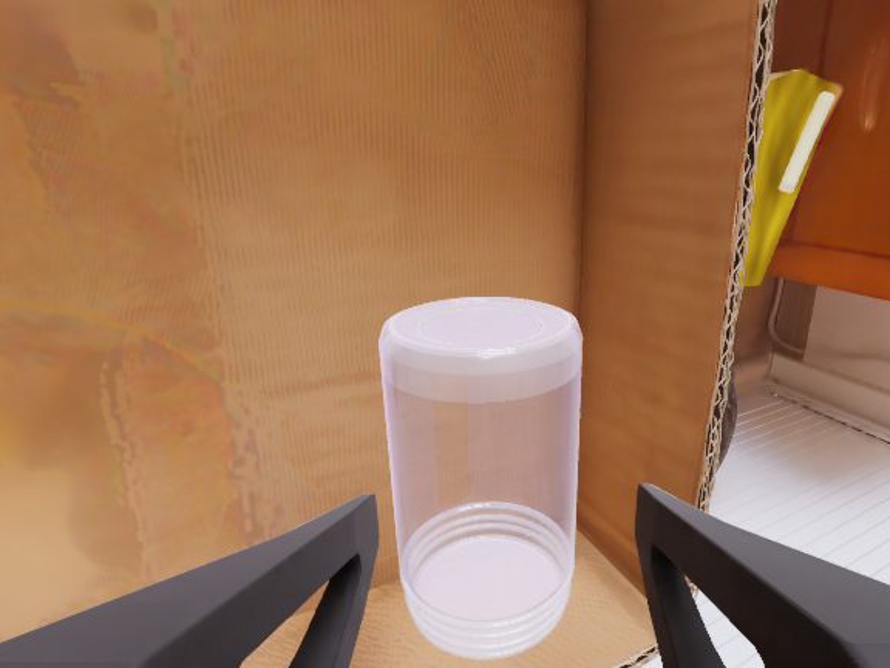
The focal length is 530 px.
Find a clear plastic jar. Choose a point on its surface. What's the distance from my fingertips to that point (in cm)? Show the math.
Where the fingertips would meet: at (506, 512), depth ≈ 12.8 cm
Clear plastic jar: at (496, 356), depth ≈ 11.6 cm
Ahead = object depth - fingertip depth = 11.6 - 12.8 = -1.2 cm
Right of the fingertips ≈ -0.2 cm
Down from the fingertips ≈ -3.8 cm
Straight-line distance = sqrt(ahead^2 + right^2 + down^2) = sqrt((-1.2)^2 + (-0.2)^2 + (-3.8)^2) = 4.0 cm
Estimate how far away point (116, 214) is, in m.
0.12
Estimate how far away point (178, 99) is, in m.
0.12
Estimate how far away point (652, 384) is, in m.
0.16
